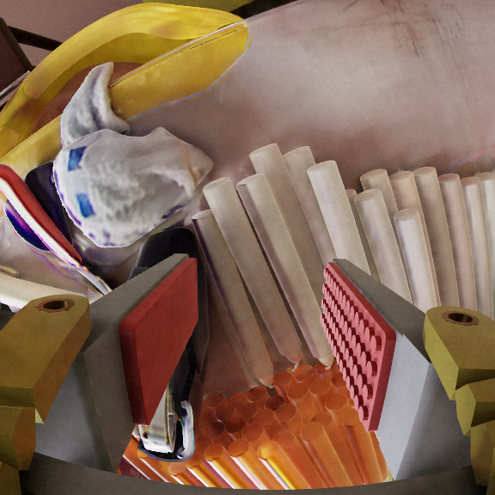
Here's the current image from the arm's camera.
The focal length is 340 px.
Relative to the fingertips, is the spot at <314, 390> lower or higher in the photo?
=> In the photo, the spot at <314, 390> appears lower than the fingertips.
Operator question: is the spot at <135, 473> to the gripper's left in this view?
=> yes
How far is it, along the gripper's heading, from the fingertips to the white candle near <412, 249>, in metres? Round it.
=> Roughly 0.16 metres.
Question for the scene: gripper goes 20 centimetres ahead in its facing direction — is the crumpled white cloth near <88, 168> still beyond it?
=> no
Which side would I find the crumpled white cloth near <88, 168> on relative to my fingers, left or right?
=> Looks like left.
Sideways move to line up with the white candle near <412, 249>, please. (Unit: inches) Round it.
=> Maybe 5 inches right.
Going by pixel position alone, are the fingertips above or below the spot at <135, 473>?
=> In the photo, the fingertips are above the spot at <135, 473>.
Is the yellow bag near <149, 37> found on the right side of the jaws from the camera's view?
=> no
